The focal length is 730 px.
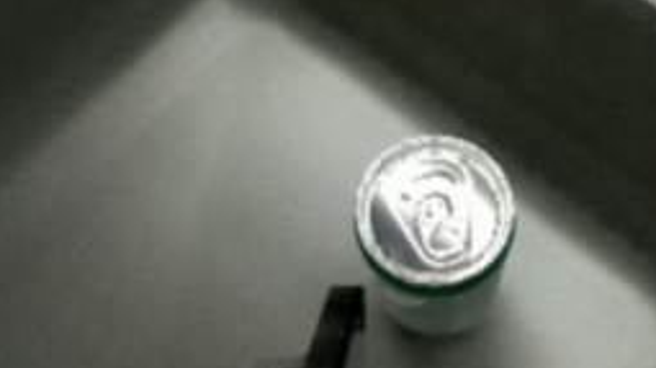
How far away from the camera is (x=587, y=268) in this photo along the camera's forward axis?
32.9 centimetres

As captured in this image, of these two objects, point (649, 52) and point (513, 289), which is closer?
point (649, 52)

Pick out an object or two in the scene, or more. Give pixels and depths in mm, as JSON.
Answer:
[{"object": "drink can", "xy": [423, 214], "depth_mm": 245}]

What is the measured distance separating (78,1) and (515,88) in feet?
0.681

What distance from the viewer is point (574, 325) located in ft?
1.053

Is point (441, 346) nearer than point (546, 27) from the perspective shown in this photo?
No

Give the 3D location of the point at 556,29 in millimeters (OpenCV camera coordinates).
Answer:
(92, -63, 286)

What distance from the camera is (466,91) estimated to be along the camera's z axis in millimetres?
356

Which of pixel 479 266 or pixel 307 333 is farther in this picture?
pixel 307 333

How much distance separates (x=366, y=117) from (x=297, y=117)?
36 millimetres

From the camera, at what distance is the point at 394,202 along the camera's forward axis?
250 millimetres

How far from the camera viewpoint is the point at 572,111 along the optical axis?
12.52 inches

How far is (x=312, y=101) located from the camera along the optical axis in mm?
382

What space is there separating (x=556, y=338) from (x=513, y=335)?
2.0 centimetres

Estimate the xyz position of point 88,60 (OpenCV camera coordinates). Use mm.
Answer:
(-115, -60, 382)

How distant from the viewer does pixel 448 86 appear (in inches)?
14.20

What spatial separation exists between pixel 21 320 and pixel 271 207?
0.125 metres

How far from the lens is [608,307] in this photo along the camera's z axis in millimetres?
321
